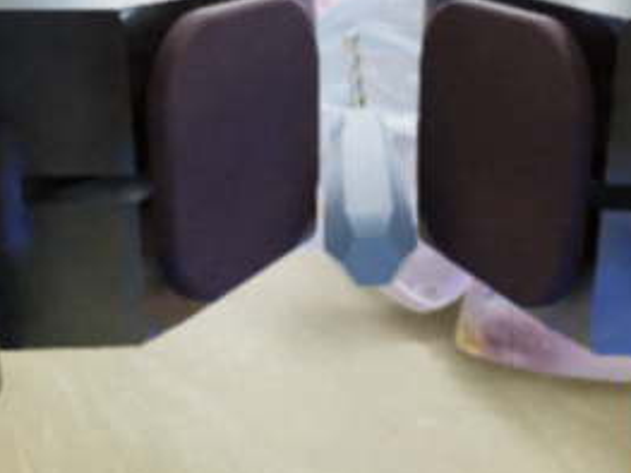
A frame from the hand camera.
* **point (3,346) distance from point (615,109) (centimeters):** 6.3
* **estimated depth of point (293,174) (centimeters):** 12.7
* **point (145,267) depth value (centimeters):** 10.8
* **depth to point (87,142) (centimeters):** 10.3
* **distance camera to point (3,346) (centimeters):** 10.9
